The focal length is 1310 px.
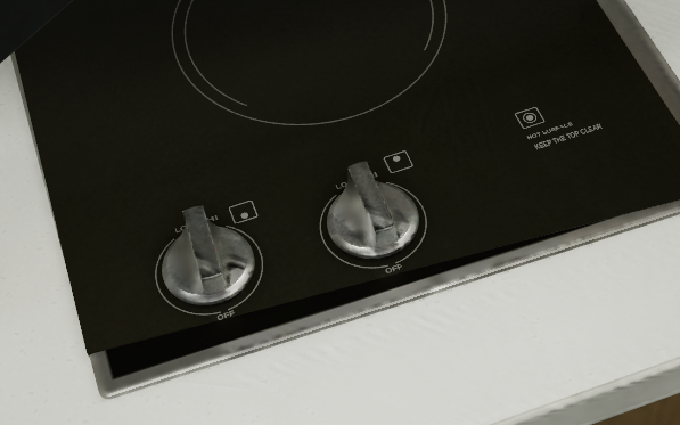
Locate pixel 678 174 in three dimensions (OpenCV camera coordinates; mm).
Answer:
(156, -17, 602)

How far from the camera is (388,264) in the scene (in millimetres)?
583

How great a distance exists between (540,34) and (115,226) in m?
0.233

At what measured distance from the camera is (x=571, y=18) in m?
0.665

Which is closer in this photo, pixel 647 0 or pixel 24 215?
pixel 24 215

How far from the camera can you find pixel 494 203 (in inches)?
23.61

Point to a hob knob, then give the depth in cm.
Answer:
(386, 220), 57.1 cm

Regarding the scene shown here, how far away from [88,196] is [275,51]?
12.3 centimetres

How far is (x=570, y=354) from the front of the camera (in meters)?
0.556

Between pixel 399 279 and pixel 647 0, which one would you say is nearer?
pixel 399 279

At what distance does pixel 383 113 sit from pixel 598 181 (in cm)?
10.9

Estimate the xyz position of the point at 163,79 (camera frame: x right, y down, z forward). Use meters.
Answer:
(-0.089, -0.067, 0.659)

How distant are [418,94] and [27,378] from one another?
230 millimetres

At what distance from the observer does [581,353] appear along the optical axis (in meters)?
0.556

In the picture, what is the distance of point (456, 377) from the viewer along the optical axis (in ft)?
1.815

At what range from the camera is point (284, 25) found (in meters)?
0.676

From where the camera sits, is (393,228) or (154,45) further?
(154,45)

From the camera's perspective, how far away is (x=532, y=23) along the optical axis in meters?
0.665
